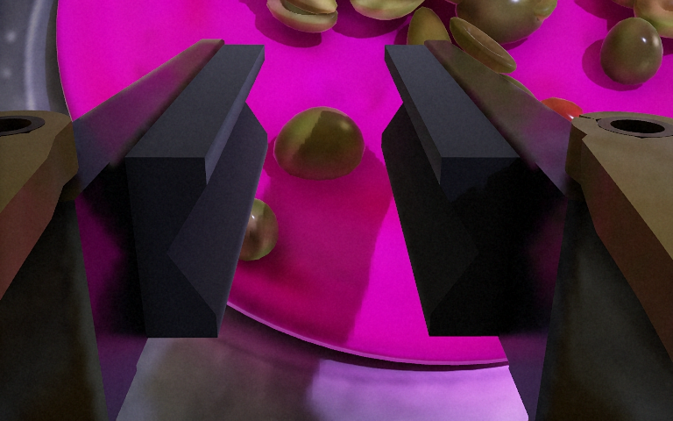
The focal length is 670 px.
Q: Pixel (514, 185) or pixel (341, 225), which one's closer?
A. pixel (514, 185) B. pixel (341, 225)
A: A. pixel (514, 185)
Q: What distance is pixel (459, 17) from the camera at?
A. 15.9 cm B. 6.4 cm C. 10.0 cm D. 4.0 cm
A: A. 15.9 cm
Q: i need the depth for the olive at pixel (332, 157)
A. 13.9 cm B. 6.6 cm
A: A. 13.9 cm
